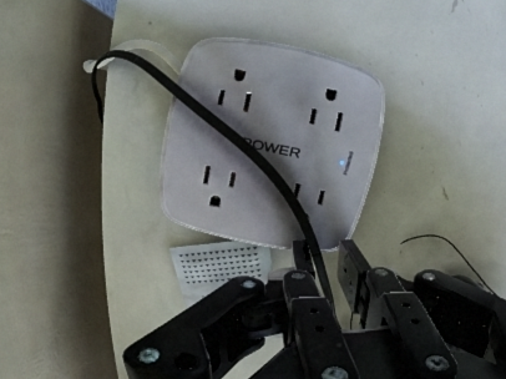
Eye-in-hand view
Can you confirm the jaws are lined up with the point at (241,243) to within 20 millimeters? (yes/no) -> No.
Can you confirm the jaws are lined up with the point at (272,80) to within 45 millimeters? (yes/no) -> No.
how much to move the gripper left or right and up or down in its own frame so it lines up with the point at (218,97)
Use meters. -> Left by 0.051 meters; up by 0.079 meters.
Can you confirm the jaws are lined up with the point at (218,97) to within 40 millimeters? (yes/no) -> No.
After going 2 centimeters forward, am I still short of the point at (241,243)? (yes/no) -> Yes.
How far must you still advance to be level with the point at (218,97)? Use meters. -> 0.006 meters.
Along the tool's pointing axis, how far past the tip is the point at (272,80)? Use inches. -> 0.2 inches.
